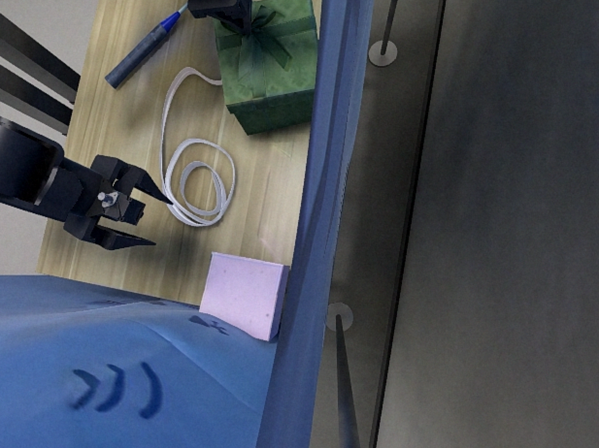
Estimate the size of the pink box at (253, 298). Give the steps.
True size ~ 13.5 cm
Endpoints: (203, 288), (283, 304)
Size in the image = sqrt((283 - 203)**2 + (304 - 288)**2) = 82 px
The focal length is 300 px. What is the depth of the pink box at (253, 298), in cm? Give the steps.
Distance = focal length * true size / size in the image = 300 * 13.5 / 82 = 49.4 cm
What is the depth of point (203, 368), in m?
0.314
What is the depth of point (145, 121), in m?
0.609
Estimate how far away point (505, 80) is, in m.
0.562
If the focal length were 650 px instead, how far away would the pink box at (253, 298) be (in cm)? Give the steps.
Distance = focal length * true size / size in the image = 650 * 13.5 / 82 = 107.0 cm
